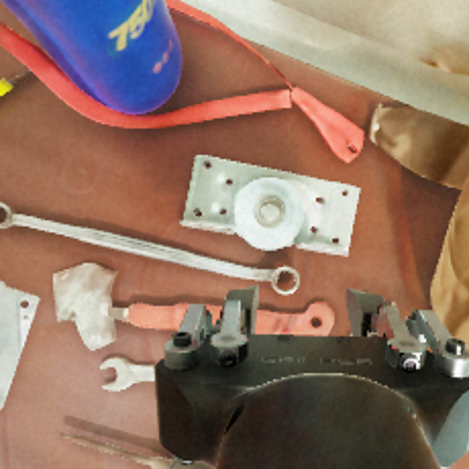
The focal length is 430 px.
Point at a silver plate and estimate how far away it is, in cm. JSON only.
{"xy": [278, 215], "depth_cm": 27.5}
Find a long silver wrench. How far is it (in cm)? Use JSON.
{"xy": [123, 243], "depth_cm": 27.7}
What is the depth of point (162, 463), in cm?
27.1
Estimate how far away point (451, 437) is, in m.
0.114
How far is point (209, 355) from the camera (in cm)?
12.7
